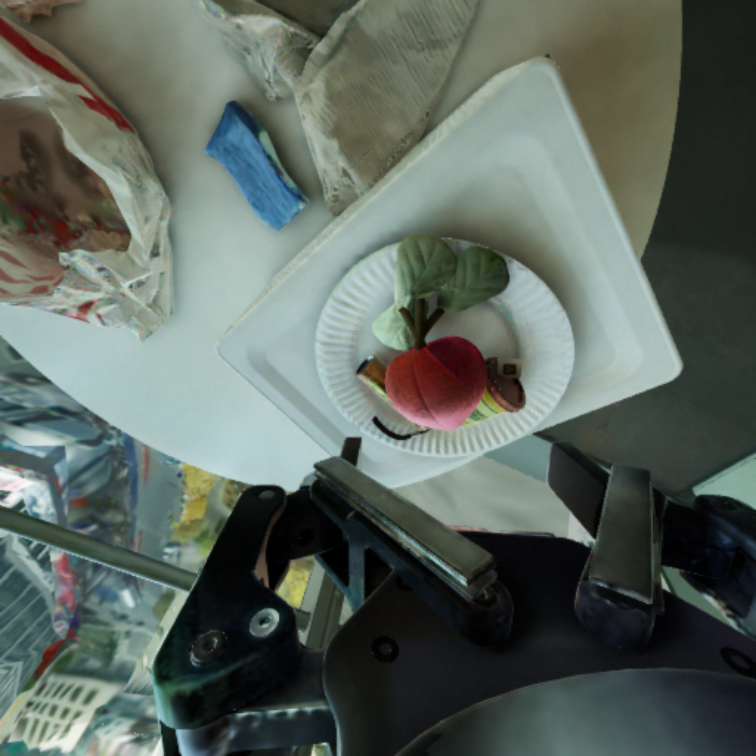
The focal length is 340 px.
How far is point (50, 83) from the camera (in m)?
0.322
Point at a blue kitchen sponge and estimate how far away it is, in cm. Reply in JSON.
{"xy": [231, 141], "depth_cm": 36.4}
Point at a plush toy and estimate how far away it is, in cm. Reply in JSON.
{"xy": [448, 384], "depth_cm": 23.2}
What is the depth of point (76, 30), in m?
0.343
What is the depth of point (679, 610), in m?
0.070
